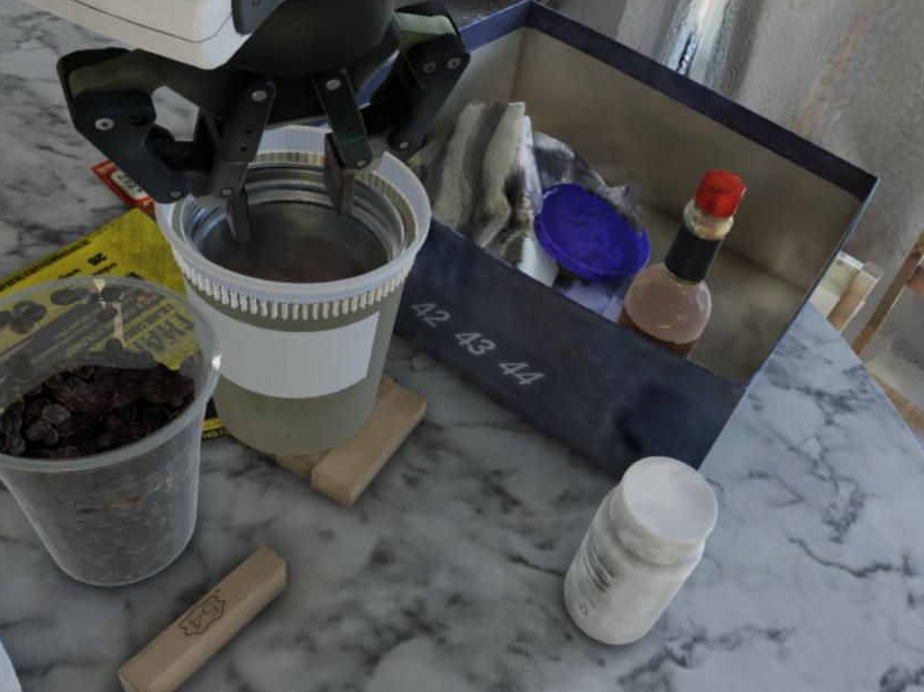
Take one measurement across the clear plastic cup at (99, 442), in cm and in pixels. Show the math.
True size ≈ 14.1 cm
Edge pixels: (99, 273), (99, 585)
Size in pixels = 585 - 273 = 312 px
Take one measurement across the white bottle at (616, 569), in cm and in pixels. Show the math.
True size ≈ 4.9 cm
Edge pixels: (580, 546), (669, 602)
Size in pixels = √((669 - 580)² + (602 - 546)²) = 105 px
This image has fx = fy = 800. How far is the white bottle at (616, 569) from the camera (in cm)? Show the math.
Depth = focal length × true size / size in pixels = 800 × 4.9 / 105 = 37.3 cm
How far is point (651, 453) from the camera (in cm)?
44.5
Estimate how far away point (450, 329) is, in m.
0.479
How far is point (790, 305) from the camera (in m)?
0.630
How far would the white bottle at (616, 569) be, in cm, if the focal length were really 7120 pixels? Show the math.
Depth = focal length × true size / size in pixels = 7120 × 4.9 / 105 = 332.3 cm
